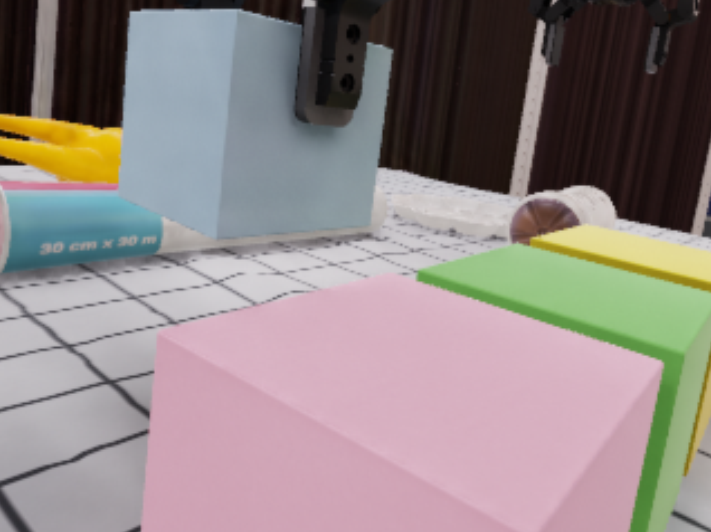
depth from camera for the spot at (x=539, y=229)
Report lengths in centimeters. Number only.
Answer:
45.4
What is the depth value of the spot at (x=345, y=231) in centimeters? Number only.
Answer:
49.3
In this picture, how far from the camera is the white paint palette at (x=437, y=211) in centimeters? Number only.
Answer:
66.9
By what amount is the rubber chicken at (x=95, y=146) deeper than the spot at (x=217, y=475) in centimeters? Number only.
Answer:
40.5
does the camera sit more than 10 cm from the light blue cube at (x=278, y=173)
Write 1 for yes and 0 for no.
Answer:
1
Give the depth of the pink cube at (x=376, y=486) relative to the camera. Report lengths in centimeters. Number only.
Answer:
7.9
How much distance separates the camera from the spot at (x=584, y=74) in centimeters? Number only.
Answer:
126.3
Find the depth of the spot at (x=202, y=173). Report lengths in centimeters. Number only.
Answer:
18.9
